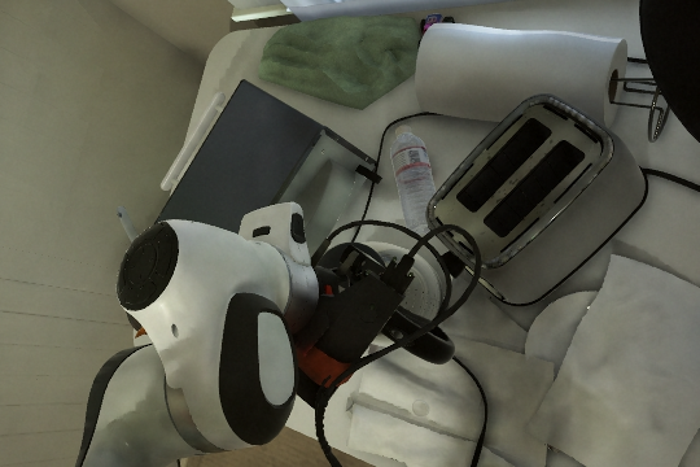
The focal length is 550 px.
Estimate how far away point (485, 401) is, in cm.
78.9
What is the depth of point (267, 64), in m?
1.16
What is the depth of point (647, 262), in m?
0.73
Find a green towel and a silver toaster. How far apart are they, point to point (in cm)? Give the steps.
Green towel: at (353, 66), depth ≈ 104.5 cm
Silver toaster: at (550, 199), depth ≈ 63.9 cm
Difference in the image plane ≈ 33.2 cm
Depth difference = 104.5 - 63.9 = 40.6 cm
Straight-line distance = sqrt(difference in the image plane^2 + depth difference^2) = sqrt(33.2^2 + 40.6^2) = 52.4 cm
